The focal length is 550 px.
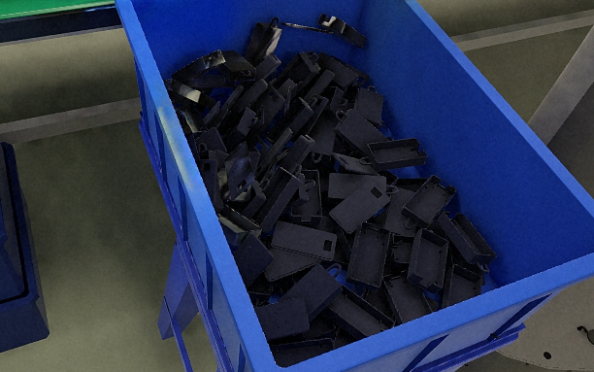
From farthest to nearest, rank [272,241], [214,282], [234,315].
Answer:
[272,241]
[214,282]
[234,315]

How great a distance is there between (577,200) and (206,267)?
34.3cm

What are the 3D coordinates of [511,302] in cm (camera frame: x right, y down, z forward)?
(16.5, 9.0, 42.3)

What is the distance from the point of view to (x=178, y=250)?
868mm

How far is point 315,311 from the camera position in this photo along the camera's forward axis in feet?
1.757

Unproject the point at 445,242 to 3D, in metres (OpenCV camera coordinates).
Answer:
(0.166, 0.063, 0.612)

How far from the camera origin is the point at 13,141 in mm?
1231

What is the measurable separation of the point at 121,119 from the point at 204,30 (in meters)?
0.706

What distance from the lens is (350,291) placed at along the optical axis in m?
0.572

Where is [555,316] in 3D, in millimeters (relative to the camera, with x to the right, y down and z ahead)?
(433, 218, 923)

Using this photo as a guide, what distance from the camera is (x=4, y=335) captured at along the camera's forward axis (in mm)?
1054

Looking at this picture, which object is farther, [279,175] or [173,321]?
[173,321]

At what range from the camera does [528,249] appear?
57.2cm

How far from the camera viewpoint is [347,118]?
678 mm

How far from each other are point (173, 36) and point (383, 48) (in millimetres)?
276

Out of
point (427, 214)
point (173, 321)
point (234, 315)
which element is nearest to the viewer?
point (234, 315)

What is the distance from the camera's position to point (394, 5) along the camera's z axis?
68.6 cm

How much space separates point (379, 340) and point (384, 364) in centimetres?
10.8

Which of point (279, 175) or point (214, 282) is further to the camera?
point (279, 175)

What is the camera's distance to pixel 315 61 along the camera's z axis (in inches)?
28.50

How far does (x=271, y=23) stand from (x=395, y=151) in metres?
0.225

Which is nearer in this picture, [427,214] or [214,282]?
[214,282]

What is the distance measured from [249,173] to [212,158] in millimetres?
68
